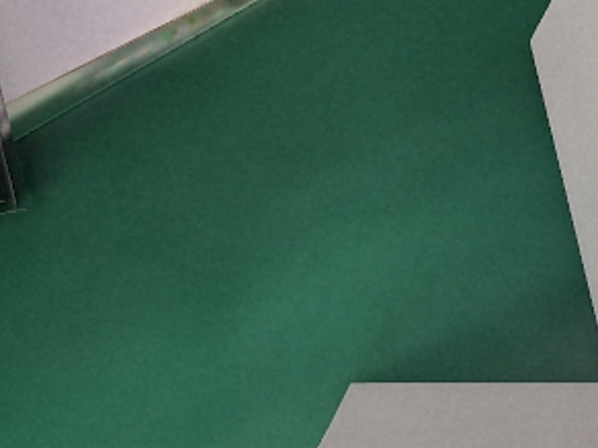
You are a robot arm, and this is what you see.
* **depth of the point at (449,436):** 30.7cm
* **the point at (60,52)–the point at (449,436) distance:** 23.2cm
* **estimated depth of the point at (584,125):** 26.1cm
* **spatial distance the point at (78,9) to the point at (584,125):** 23.3cm
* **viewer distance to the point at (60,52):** 40.0cm
